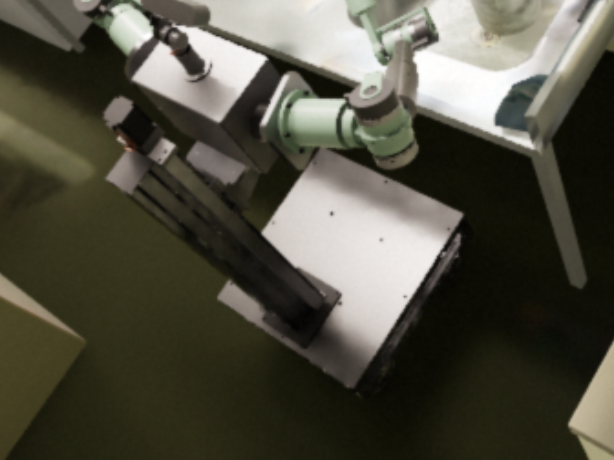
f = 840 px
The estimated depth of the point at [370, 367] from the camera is 2.32m.
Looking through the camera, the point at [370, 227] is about 2.47m away.
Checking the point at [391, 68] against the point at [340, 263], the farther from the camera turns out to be the point at [340, 263].
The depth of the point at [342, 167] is 2.59m.
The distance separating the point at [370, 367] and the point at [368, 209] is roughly 0.47m.
